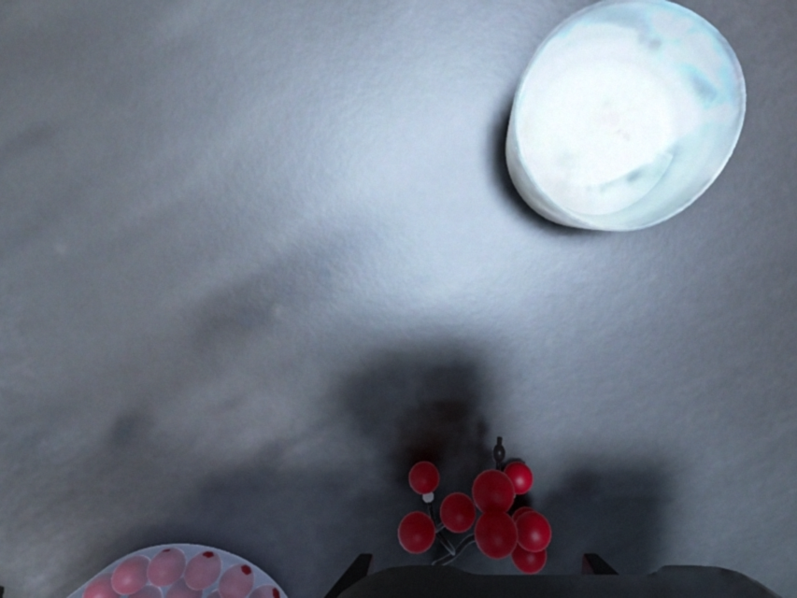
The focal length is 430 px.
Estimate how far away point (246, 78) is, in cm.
14.4
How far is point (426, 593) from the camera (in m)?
0.035
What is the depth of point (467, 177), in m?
0.152
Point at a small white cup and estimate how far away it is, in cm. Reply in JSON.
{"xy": [650, 139], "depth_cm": 13.3}
